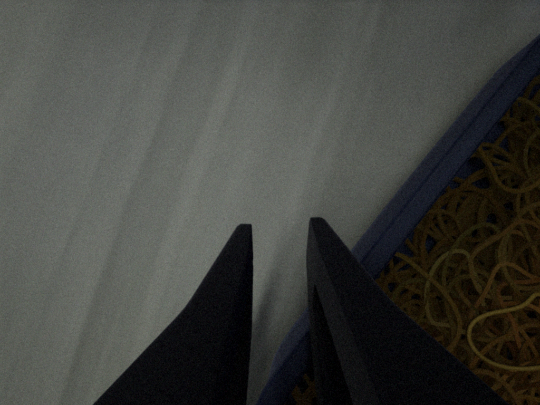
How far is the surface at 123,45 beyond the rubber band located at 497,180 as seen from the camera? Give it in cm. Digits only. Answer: 3.2
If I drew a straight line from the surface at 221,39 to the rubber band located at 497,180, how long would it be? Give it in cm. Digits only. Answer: 14.3
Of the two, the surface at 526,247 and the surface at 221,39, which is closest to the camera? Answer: surface at 526,247
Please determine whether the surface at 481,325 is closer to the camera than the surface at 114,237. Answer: yes
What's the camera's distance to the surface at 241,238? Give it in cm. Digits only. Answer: 7.7
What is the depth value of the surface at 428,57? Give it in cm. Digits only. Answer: 18.0
